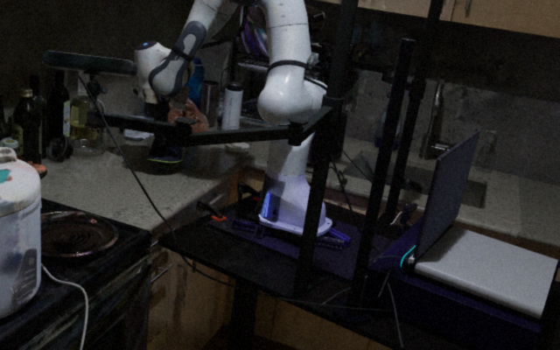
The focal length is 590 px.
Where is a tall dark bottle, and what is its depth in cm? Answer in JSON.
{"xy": [58, 113], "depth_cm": 198.5}
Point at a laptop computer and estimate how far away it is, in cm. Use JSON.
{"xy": [502, 285], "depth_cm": 126.6}
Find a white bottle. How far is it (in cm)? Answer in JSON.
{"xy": [234, 108], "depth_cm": 238.8}
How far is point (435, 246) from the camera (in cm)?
142.3
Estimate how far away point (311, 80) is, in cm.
157.2
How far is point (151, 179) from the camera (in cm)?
189.9
